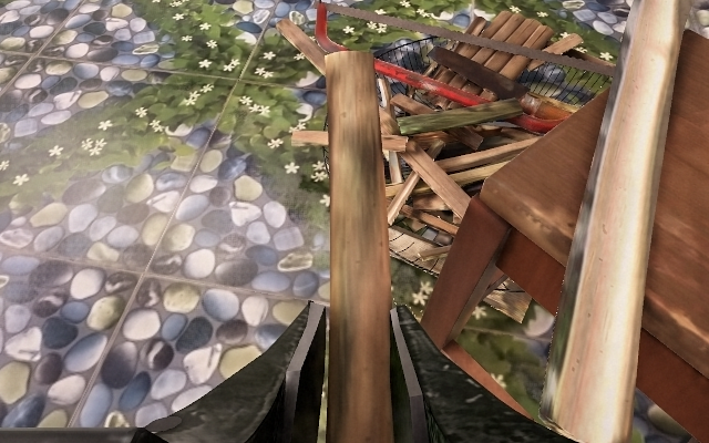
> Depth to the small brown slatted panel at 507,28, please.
About 86.2 cm.
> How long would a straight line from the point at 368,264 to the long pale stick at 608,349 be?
About 13.9 cm.
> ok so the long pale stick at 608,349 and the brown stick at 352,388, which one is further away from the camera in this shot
The long pale stick.
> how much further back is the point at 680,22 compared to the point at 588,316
About 12.6 cm.
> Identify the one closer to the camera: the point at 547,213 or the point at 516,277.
The point at 547,213.
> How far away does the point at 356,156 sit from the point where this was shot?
About 16.9 cm.
